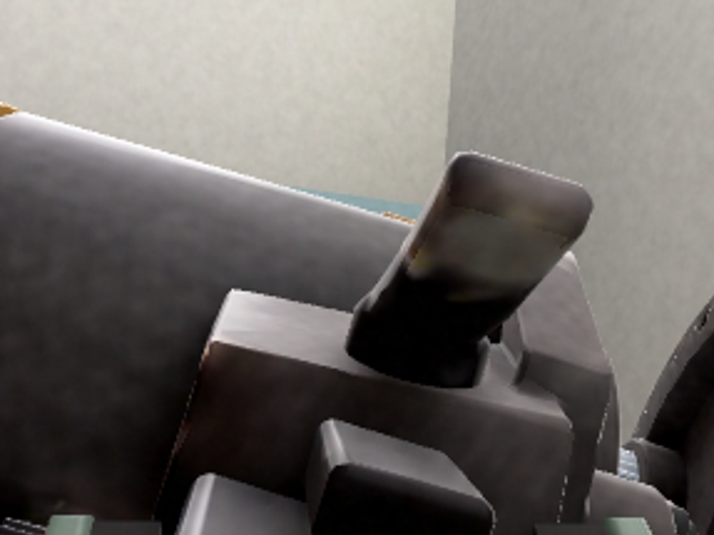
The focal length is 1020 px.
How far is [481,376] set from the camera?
5.38 inches

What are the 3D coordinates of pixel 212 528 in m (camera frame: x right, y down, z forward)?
(-0.014, 0.026, 0.100)

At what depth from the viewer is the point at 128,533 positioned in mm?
108

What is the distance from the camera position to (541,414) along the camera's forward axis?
0.429 feet

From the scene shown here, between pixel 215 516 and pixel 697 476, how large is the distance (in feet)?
0.590

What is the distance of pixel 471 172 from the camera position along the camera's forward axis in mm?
100

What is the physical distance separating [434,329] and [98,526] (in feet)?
0.156

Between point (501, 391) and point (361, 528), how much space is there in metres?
0.042

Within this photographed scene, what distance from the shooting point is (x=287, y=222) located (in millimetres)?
172

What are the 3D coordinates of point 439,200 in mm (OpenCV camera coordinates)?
(8, -7, 103)

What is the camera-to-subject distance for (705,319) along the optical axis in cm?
26.5

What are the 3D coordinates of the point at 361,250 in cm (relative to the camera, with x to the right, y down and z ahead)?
(0.1, -0.3, 17.2)

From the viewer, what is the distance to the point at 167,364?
0.500 feet

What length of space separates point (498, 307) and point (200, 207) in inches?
2.71

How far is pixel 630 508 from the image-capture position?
0.140 metres

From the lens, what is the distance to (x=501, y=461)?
0.127 metres
